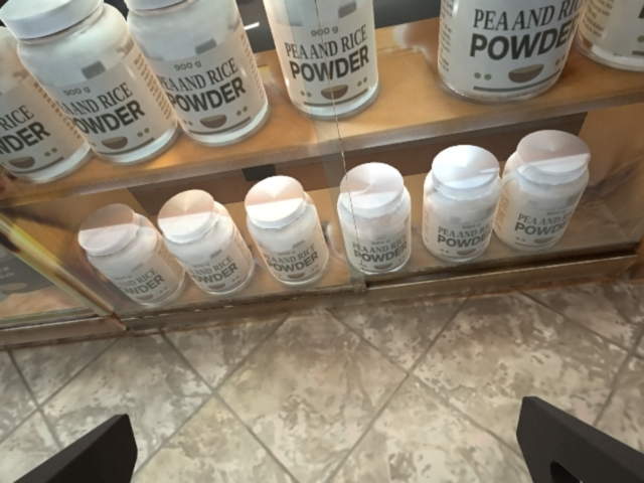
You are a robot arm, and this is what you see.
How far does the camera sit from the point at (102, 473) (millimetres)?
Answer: 88 millimeters
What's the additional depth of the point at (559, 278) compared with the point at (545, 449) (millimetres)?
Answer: 847 millimeters
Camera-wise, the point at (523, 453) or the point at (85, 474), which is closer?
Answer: the point at (85, 474)
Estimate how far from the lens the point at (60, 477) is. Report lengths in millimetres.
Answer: 75 millimeters
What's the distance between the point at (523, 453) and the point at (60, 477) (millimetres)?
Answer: 104 millimeters
